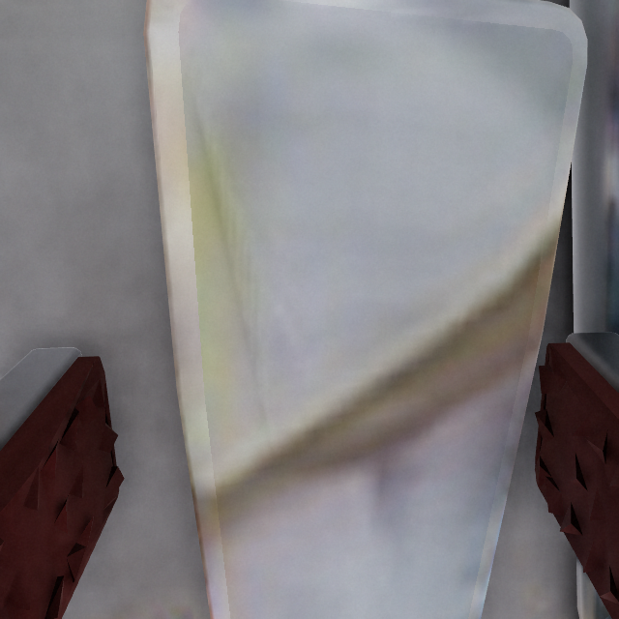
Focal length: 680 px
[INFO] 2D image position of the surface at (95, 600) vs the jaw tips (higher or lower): Lower
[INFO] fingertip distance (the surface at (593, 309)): 3.5 centimetres
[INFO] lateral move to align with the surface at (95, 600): Left by 3.4 centimetres
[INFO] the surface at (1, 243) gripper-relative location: Left by 4.1 centimetres, then up by 1.5 centimetres, then forward by 2.0 centimetres
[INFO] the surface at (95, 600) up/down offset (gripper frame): Down by 3.9 centimetres
